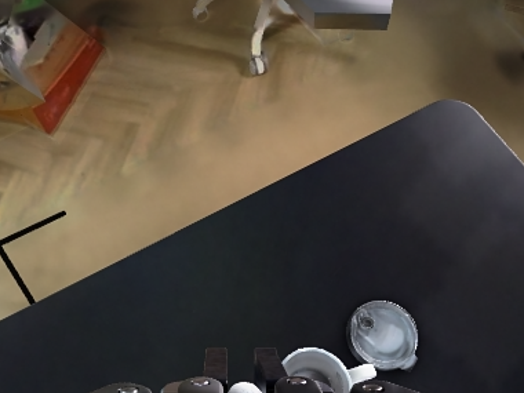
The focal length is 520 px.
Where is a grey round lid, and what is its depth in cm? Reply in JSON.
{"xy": [385, 334], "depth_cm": 70.2}
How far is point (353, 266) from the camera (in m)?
0.754
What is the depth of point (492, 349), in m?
0.687
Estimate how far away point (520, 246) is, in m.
0.737
